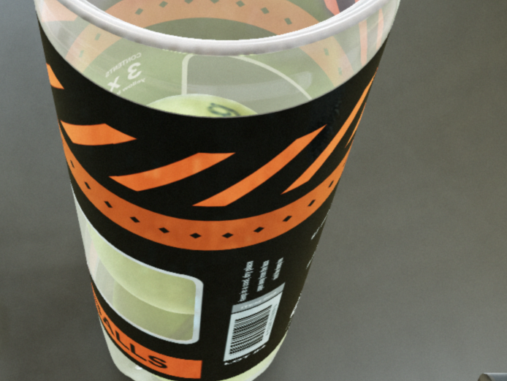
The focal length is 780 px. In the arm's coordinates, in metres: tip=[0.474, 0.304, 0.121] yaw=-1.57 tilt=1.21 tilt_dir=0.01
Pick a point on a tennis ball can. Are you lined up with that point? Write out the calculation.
Tennis ball can: pixel (253, 25)
Going straight down, the gripper lands: below the image
Error right in the image ~ 0.022 m
Error up in the image ~ 0.108 m
Image right, in the arm's axes = (cos(yaw), sin(yaw)) = (cos(-1.57), sin(-1.57)) = (0.001, -1.000)
Image up, in the arm's axes = (-sin(yaw), cos(yaw)) = (1.000, 0.001)
Move = error right * image right + error up * image up = 0.022 * (0.001, -1.000) + 0.108 * (1.000, 0.001) = (0.108, -0.022) m
Target = tip + move = (0.474, 0.304) + (0.108, -0.022) = (0.582, 0.282) m
Length of the move = sqrt(0.108**2 + (-0.022)**2) = 0.110 m
Lined up (within 0.02 m)? 0.110 >= 0.02, so no
